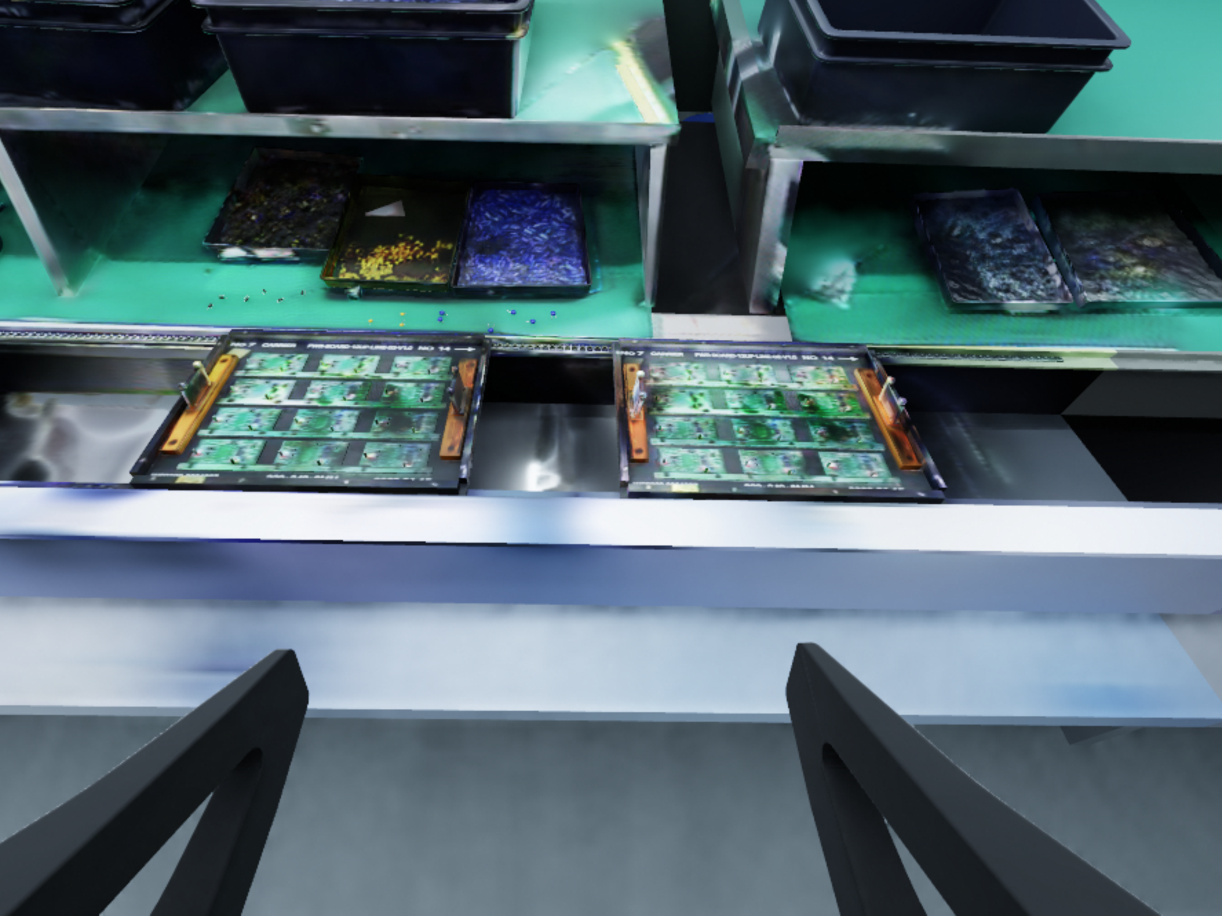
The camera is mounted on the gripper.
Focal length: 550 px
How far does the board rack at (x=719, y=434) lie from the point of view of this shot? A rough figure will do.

around 60 cm

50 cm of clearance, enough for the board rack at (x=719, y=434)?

yes

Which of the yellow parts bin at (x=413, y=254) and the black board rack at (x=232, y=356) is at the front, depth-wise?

the black board rack

